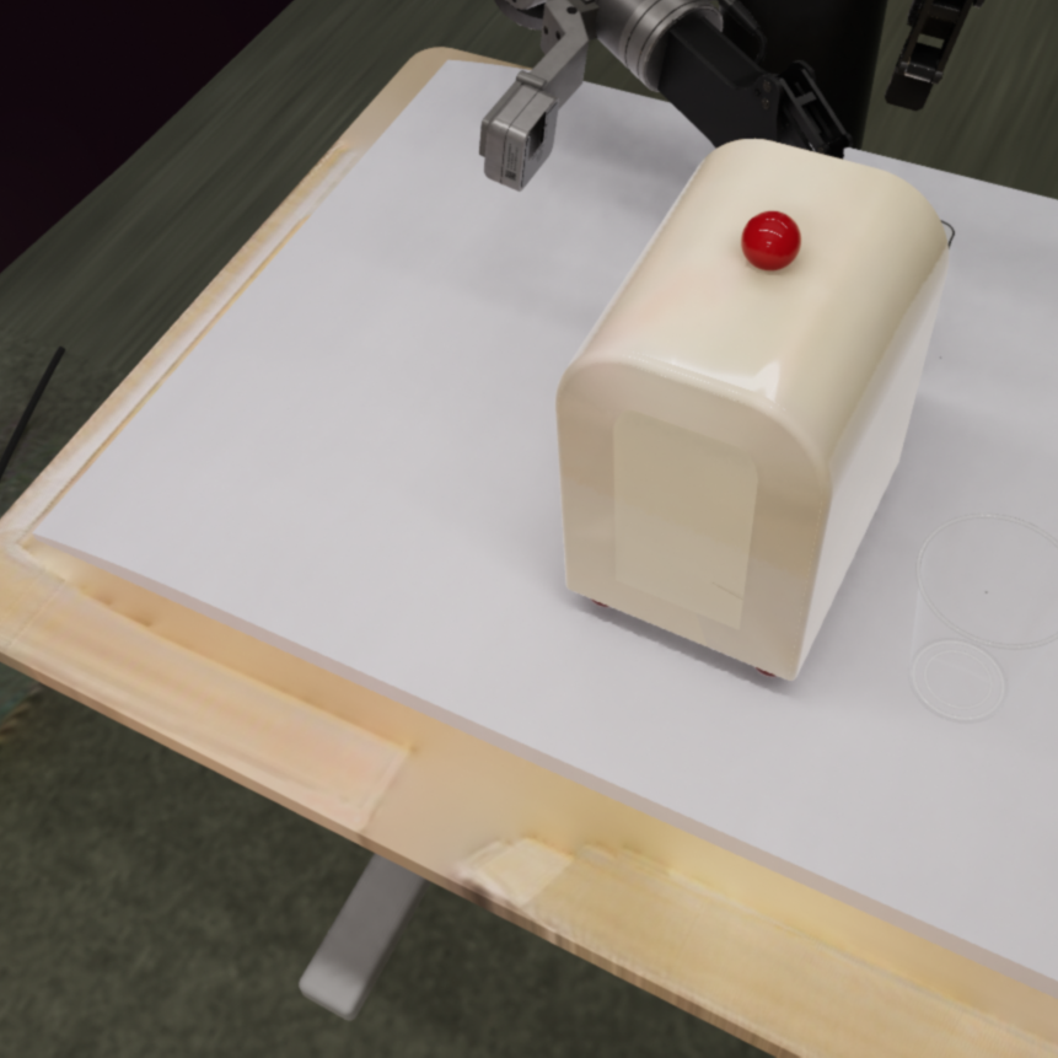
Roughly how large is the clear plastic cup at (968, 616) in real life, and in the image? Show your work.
Actual size ~ 10.3 cm
Edges: (910, 685), (1043, 530)
Size in pixels = sqrt((1043 - 910)**2 + (685 - 530)**2) = 204 px
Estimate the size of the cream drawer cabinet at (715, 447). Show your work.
Actual size ~ 24.1 cm
Edges: (636, 617), (851, 161)
Size in pixels = sqrt((851 - 636)**2 + (617 - 161)**2) = 504 px
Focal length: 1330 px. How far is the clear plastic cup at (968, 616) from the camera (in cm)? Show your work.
Depth = focal length * actual size / size in pixels = 1330 * 10.3 / 204 = 67.2 cm
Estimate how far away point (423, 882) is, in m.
1.286
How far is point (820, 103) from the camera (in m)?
0.681
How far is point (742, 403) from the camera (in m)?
0.513
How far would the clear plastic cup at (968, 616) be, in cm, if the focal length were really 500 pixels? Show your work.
Depth = focal length * actual size / size in pixels = 500 * 10.3 / 204 = 25.2 cm
